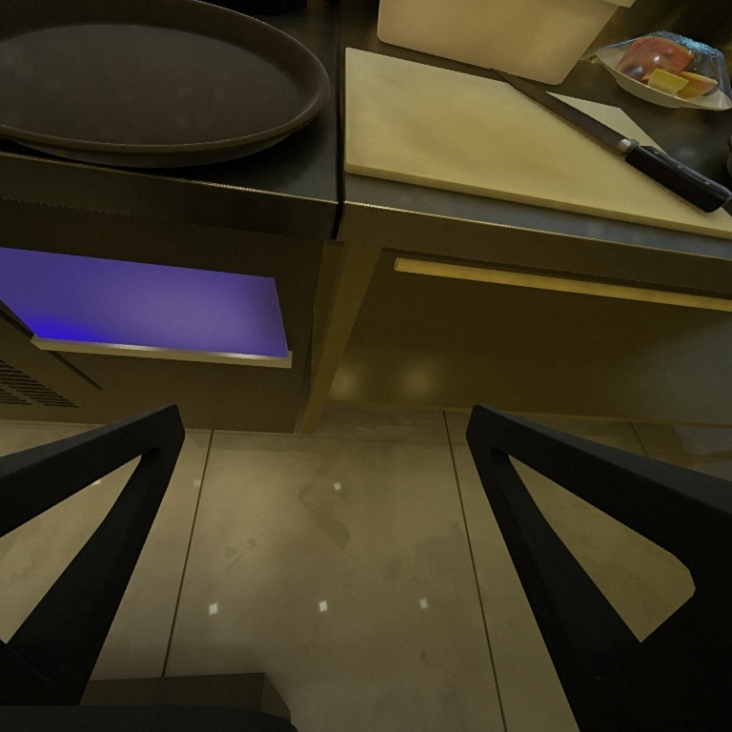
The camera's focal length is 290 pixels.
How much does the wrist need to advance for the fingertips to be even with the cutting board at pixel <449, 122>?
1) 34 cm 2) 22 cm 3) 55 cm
1
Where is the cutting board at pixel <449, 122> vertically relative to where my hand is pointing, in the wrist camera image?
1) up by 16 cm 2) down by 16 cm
1
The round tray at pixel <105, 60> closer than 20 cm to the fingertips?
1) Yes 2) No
2
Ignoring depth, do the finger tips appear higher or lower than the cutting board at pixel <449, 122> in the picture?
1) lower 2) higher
1
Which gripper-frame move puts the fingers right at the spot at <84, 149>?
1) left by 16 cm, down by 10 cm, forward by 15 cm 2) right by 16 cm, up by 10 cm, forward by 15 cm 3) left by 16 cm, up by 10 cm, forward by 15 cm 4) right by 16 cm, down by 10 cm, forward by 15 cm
3
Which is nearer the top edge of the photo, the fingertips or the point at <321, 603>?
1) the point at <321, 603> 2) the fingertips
2
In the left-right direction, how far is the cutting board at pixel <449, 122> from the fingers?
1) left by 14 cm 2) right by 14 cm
2
